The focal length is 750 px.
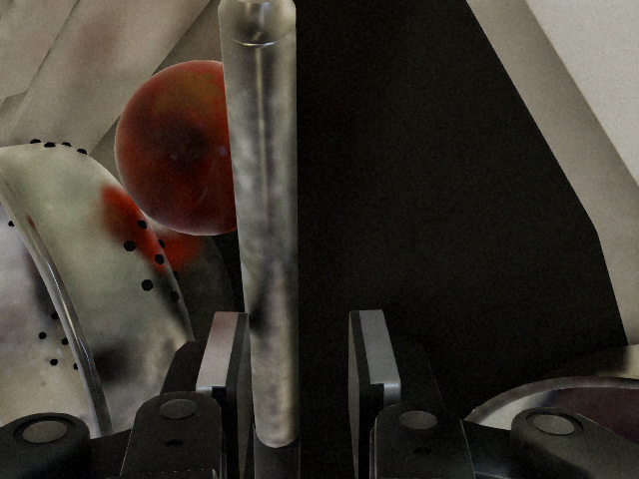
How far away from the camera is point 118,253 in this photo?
15.2cm

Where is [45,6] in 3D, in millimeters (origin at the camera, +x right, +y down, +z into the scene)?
(-52, -44, 144)

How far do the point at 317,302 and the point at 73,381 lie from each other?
8.3 cm

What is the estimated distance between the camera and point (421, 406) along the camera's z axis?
0.364ft

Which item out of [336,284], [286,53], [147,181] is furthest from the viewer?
[336,284]

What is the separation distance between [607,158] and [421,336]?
0.206ft

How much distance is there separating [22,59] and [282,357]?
0.273 ft

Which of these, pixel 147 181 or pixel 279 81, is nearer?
pixel 279 81

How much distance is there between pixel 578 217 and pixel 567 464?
0.184 feet

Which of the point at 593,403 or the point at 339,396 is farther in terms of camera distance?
the point at 339,396

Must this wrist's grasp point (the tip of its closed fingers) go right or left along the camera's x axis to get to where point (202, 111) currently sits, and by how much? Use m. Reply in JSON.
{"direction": "left", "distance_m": 0.020}

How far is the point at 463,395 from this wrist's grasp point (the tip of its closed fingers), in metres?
0.043

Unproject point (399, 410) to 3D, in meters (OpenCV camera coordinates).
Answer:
(0.012, 0.025, 0.110)

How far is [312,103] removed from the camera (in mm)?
167

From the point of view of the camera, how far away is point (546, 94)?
0.131 meters

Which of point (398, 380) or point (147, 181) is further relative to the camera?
point (147, 181)

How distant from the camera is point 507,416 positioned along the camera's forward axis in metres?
0.151

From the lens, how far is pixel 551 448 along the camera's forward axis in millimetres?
95

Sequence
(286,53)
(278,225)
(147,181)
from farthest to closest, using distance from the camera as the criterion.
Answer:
(147,181) > (278,225) > (286,53)

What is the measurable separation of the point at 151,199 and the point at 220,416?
0.198ft

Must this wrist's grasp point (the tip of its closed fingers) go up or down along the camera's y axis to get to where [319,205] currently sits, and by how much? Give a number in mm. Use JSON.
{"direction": "up", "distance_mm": 30}

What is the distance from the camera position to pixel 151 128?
148 mm

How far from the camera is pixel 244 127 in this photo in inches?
4.46

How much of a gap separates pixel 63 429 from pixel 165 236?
0.083 metres

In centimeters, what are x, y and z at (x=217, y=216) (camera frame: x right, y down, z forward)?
(-2.1, -0.5, 15.4)

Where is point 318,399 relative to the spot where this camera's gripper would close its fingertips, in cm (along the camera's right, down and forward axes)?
(0.3, 2.2, 5.6)

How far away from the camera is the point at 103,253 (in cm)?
15.1
